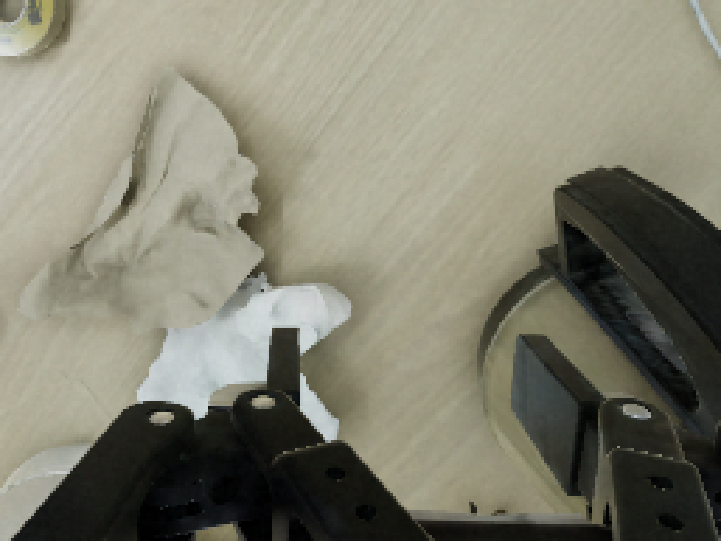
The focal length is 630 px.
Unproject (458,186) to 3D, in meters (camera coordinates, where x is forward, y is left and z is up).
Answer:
(0.359, -0.052, 0.048)

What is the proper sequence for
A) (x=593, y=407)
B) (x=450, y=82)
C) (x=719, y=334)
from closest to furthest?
1. (x=593, y=407)
2. (x=719, y=334)
3. (x=450, y=82)

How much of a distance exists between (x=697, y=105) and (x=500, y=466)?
237 millimetres

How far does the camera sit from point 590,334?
300 millimetres

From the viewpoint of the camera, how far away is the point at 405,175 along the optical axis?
1.163 feet

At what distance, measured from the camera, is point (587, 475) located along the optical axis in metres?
0.14

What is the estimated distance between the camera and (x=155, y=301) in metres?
0.34

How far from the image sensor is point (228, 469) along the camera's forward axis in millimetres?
115

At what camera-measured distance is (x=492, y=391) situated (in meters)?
0.35

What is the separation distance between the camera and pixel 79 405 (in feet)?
1.26

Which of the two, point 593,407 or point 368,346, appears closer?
point 593,407

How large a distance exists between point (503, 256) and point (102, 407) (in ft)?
0.85

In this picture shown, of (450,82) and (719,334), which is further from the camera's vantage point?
(450,82)

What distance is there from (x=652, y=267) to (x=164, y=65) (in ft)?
0.83

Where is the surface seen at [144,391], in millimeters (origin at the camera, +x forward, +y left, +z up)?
(352, 124, -68)

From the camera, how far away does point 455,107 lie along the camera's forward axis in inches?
13.59

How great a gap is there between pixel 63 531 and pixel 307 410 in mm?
277
